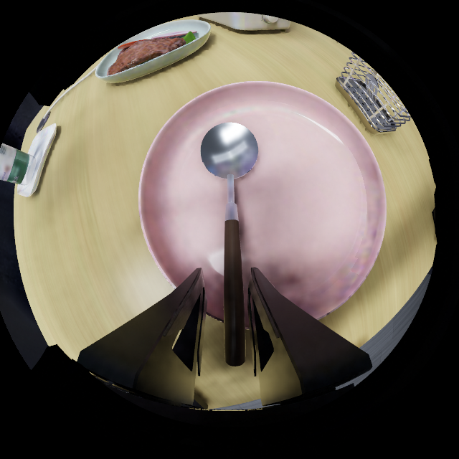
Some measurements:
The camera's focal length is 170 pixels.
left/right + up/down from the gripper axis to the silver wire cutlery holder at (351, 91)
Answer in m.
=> The alignment correction needed for the silver wire cutlery holder at (351, 91) in the tool frame is 0.173 metres to the right and 0.179 metres up.
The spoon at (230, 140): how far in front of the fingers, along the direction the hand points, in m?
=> The spoon: 0.078 metres.
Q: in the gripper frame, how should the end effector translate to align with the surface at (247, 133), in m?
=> Needs 0.018 metres to the right and 0.084 metres up to point at the surface at (247, 133).
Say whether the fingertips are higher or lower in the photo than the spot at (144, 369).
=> In the photo, the fingertips appear higher than the spot at (144, 369).
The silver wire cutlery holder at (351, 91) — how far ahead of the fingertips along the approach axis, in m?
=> The silver wire cutlery holder is 0.131 metres ahead.
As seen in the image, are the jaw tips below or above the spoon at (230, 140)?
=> In the image, the jaw tips are below the spoon at (230, 140).
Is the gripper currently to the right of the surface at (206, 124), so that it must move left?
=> yep
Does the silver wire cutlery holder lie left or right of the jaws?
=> Looks like right.
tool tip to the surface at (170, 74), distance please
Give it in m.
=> The surface at (170, 74) is 0.253 metres away.
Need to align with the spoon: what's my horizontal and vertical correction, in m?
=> 0.004 metres to the right and 0.078 metres up in the gripper's frame.
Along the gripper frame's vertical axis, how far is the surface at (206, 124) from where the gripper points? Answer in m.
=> The TCP, moving up or down in gripper coordinates to center on the surface at (206, 124), needs to go 0.095 metres up.
